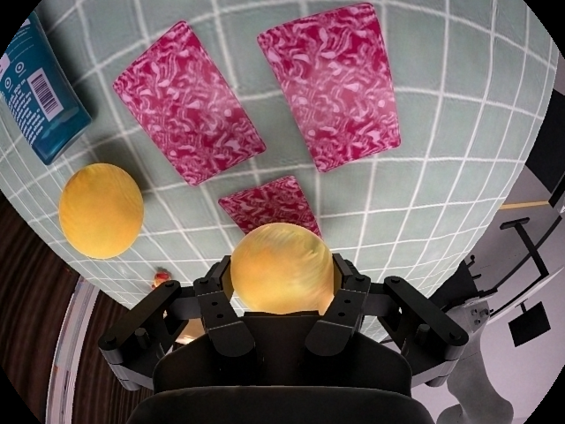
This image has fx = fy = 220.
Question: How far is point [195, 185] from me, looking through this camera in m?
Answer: Around 0.138 m.

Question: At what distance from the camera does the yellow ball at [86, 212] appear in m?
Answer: Around 0.086 m.

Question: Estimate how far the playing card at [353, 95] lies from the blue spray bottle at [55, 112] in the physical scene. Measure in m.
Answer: Around 0.161 m.

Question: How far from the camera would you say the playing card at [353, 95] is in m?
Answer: Around 0.099 m.

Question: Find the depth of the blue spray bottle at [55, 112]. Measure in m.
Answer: Around 0.063 m.

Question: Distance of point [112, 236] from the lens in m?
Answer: Around 0.099 m.

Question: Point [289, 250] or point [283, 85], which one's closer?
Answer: Point [283, 85].

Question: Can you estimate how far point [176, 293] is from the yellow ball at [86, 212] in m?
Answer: Around 0.066 m.

